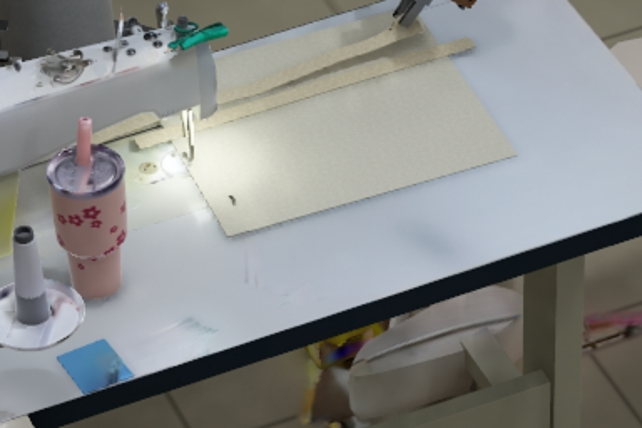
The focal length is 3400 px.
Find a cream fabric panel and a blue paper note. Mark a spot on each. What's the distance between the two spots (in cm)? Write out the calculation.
Cream fabric panel: at (264, 181), depth ≈ 431.1 cm
Blue paper note: at (89, 375), depth ≈ 406.2 cm
Offset across the image ≈ 31.8 cm
Depth offset = 431.1 - 406.2 = 24.9 cm
Straight-line distance = √(offset across the image² + depth offset²) = √(31.8² + 24.9²) = 40.4 cm
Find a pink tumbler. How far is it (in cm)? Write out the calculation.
Location: (91, 258)
Edges: (60, 244), (126, 236)
Size in pixels = √((126 - 60)² + (244 - 236)²) = 66 px
Actual size ≈ 8.1 cm
Depth = focal length · actual size / size in pixels = 3400 · 8.1 / 66 = 417.3 cm
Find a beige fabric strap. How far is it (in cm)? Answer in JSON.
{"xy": [373, 42], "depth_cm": 447.9}
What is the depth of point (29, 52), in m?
4.845
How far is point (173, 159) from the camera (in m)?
4.358
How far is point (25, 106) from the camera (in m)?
4.116
